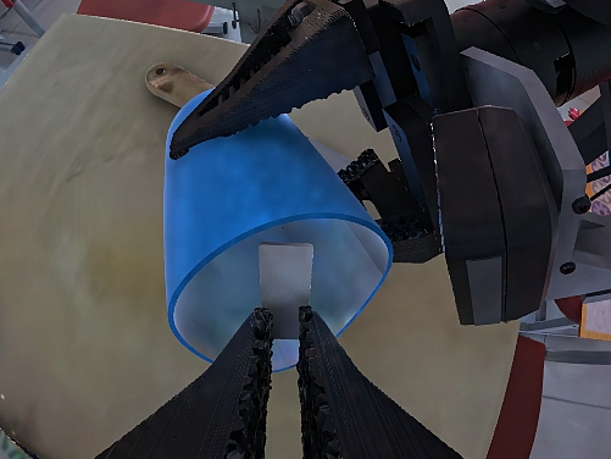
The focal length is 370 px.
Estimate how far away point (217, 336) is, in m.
0.12
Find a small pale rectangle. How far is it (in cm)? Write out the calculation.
Pixel: (288, 291)
Endpoints: (260, 290), (309, 290)
Apparent size = 309 - 260 = 49 px
Actual size: about 1.2 cm
Depth = focal length * actual size / apparent size = 370 * 1.2 / 49 = 9.1 cm
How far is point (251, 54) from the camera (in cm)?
13.0
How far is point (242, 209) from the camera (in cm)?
8.4
